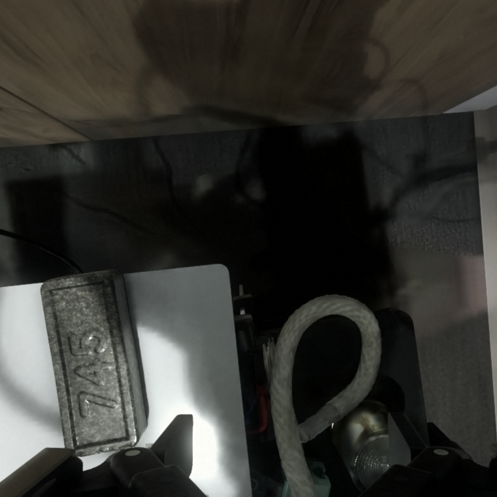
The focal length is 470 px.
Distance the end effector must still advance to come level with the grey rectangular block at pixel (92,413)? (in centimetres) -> Approximately 13.9 centimetres.
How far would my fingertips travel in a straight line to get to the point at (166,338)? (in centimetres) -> Around 19.8 centimetres to the point at (166,338).
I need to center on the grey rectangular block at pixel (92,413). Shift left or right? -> That's left.
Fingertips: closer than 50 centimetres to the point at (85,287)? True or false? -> true
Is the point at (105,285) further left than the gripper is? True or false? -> true
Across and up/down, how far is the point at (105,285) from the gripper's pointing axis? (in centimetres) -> In gripper coordinates, pointing the fingers straight at the point at (105,285) calls for a shift of 13.3 centimetres to the left and 5.3 centimetres up.
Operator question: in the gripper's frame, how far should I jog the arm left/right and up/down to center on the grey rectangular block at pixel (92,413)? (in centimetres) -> Move 14.3 centimetres to the left and 3.7 centimetres down.
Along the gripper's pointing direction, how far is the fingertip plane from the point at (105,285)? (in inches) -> 5.4 inches or so.
